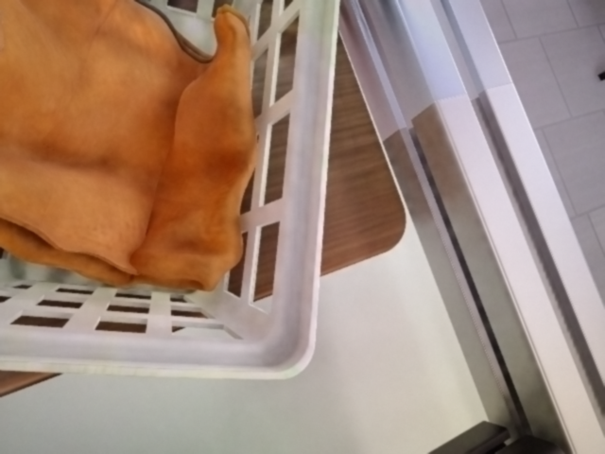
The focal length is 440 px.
Question: Quick one: depth of the white plastic basket at (26, 346)?
Answer: ~8.7 centimetres

Question: Give me the depth of the point at (279, 241).
Answer: ~11.1 centimetres

Question: camera to the point at (325, 136) longer than camera to the point at (478, 232)? (Y/N)
Answer: N

Question: the depth at the point at (10, 35)?
Answer: ~10.1 centimetres

Question: From this vantage point, how far off is the point at (488, 160)?
Answer: ~15.6 centimetres

Question: Need depth of the point at (519, 376) from the camera.
Answer: ~15.6 centimetres

Question: How far does the point at (315, 317) lie from the point of view of this shot?
Answer: ~9.7 centimetres

